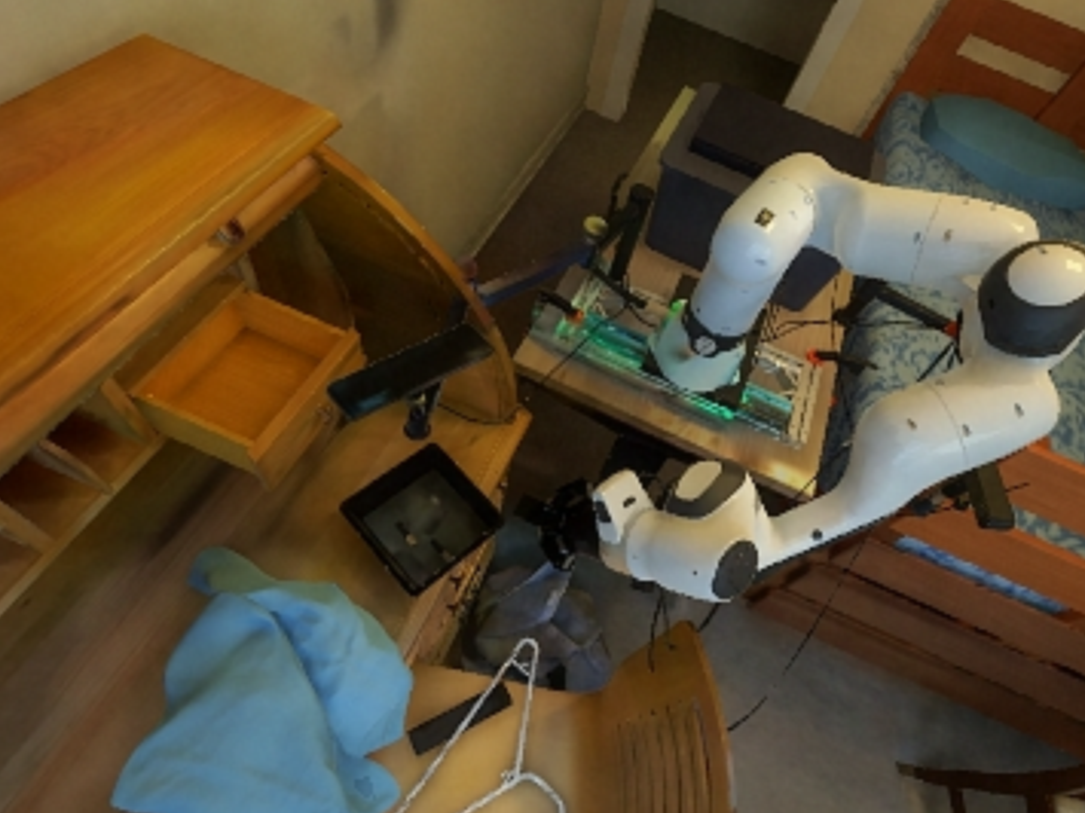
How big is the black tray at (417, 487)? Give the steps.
Actual size ~ 16.8 cm
Edges: (376, 553), (469, 476)
Size in the image = sqrt((469 - 376)**2 + (553 - 476)**2) = 121 px
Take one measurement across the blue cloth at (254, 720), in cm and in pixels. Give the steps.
Actual size ~ 25.6 cm
Edges: (165, 689), (381, 764)
Size in the image = sqrt((381 - 165)**2 + (764 - 689)**2) = 229 px
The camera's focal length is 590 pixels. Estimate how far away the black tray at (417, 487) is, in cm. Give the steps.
Depth = focal length * actual size / size in the image = 590 * 16.8 / 121 = 81.9 cm
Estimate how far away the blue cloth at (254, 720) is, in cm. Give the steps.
Depth = focal length * actual size / size in the image = 590 * 25.6 / 229 = 66.0 cm
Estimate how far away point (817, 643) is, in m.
1.734
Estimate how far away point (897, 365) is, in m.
1.489
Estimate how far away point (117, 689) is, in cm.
70.1
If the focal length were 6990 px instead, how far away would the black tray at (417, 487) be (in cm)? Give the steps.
Depth = focal length * actual size / size in the image = 6990 * 16.8 / 121 = 970.5 cm
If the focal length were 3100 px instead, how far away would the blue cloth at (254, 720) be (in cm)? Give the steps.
Depth = focal length * actual size / size in the image = 3100 * 25.6 / 229 = 346.6 cm
